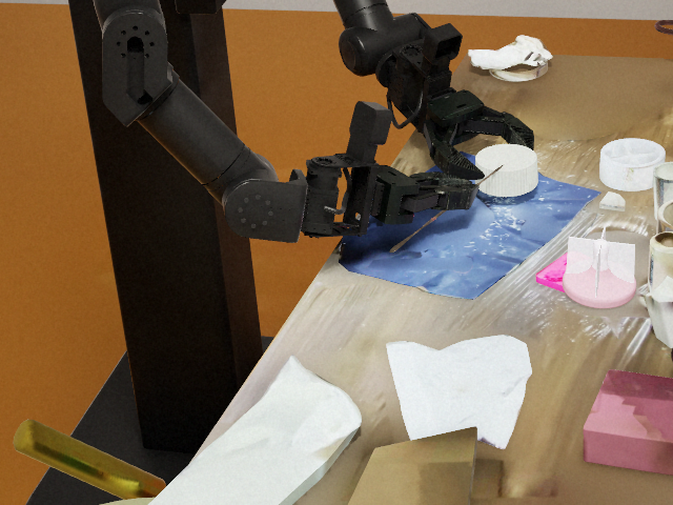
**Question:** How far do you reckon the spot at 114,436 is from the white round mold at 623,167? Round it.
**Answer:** Just about 1.0 meters.

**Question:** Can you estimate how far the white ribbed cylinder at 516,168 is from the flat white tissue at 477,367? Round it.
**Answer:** 0.4 meters

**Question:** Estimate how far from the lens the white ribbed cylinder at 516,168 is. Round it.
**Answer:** Looks like 2.3 meters.

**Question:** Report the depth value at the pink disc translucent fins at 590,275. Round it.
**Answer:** The depth is 2.1 meters.

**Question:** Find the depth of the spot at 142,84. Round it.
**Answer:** Its depth is about 1.9 meters.

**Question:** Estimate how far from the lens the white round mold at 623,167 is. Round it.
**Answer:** Approximately 2.3 meters.

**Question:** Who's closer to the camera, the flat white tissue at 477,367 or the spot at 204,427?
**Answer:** The flat white tissue at 477,367 is the nearer one.

